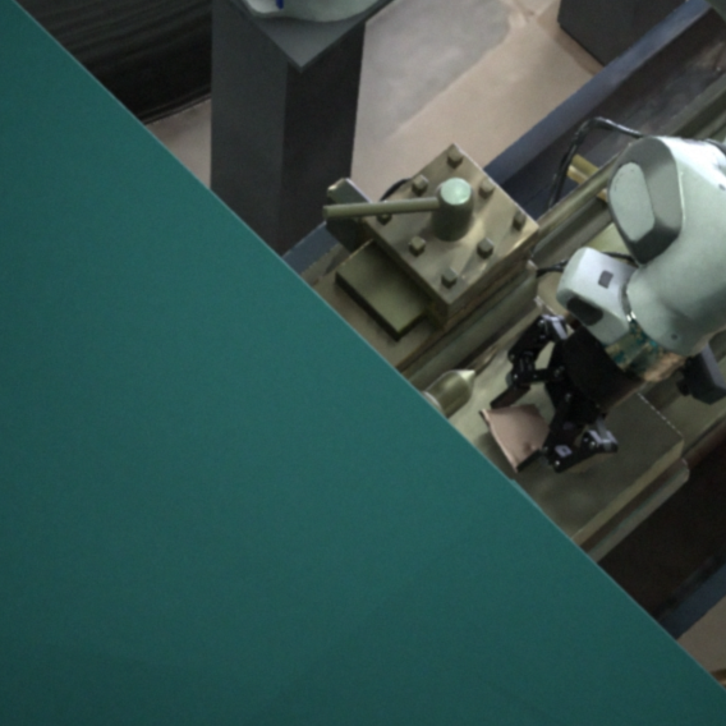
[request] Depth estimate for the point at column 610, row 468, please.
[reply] 2.90 m
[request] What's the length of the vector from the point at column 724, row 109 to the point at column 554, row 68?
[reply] 0.95 m
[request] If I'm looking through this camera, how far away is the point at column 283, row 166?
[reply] 3.44 m
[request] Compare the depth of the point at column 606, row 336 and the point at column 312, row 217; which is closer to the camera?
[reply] the point at column 606, row 336
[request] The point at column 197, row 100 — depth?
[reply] 3.94 m
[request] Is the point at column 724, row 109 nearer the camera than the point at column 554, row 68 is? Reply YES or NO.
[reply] YES
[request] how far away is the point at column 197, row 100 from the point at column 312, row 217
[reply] 0.39 m
